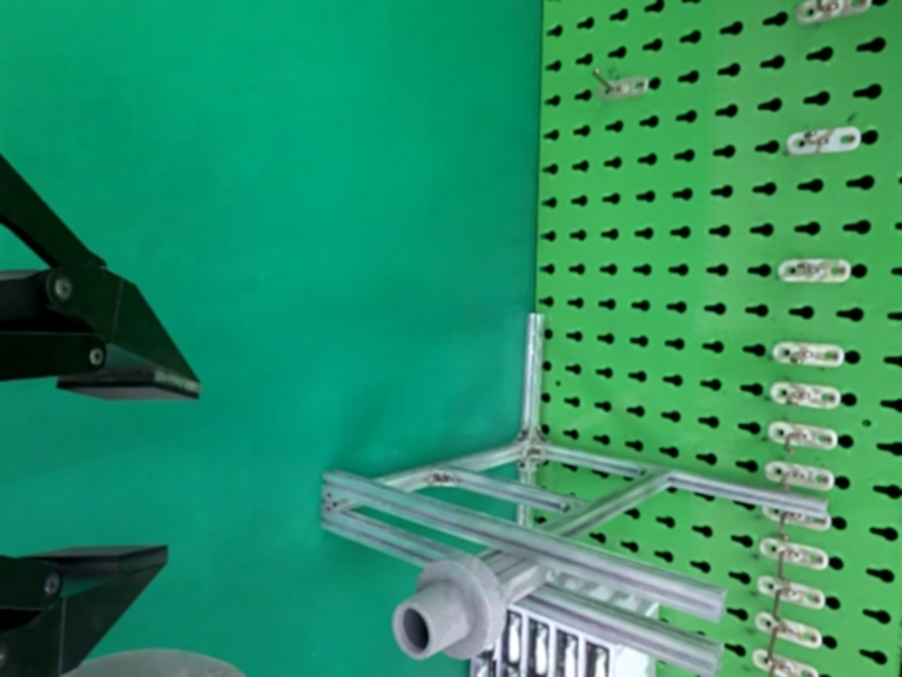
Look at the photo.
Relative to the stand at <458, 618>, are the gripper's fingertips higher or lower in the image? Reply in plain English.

The gripper's fingertips are higher in the image.

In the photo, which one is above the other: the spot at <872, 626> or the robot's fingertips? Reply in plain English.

In the photo, the robot's fingertips are above the spot at <872, 626>.

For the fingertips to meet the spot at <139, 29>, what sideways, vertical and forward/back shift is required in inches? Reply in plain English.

The gripper-frame move from the fingertips to the spot at <139, 29> is 7.3 inches to the left, 13.3 inches up and 9.0 inches forward.

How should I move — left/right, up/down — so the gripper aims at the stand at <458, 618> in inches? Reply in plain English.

Aiming the tool tip at the stand without moving forward requires 2.2 inches to the right and 3.6 inches down.

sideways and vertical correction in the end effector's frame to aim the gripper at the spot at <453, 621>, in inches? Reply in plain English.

The alignment correction needed for the spot at <453, 621> in the gripper's frame is 2.1 inches to the right and 3.7 inches down.

